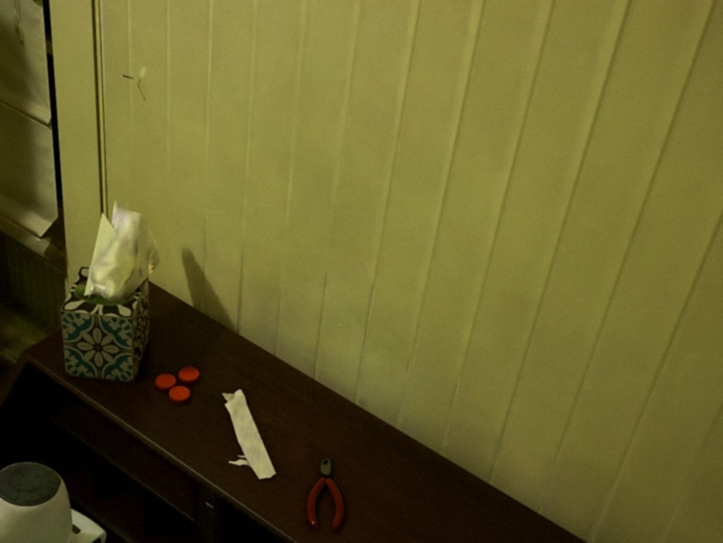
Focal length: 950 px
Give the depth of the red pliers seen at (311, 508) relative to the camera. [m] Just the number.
1.31
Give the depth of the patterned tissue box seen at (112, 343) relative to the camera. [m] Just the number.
1.44
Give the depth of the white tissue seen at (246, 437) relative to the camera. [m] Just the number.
1.41
